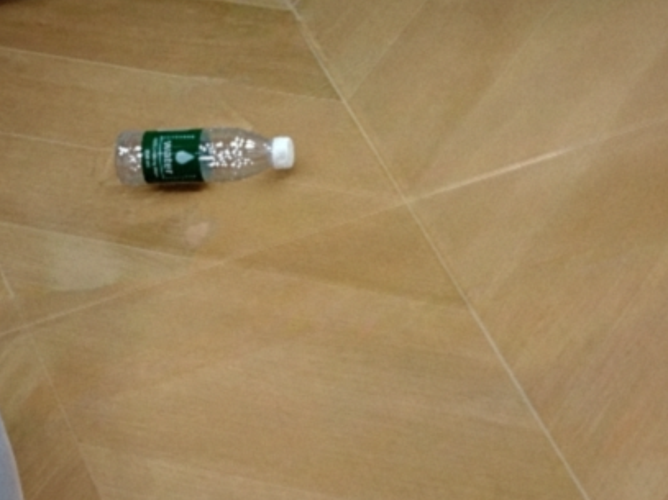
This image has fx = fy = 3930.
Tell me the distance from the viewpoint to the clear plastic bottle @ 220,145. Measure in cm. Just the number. 398
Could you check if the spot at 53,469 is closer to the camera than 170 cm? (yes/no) no
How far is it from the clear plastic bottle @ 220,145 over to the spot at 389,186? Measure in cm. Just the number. 18
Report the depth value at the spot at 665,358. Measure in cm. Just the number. 368
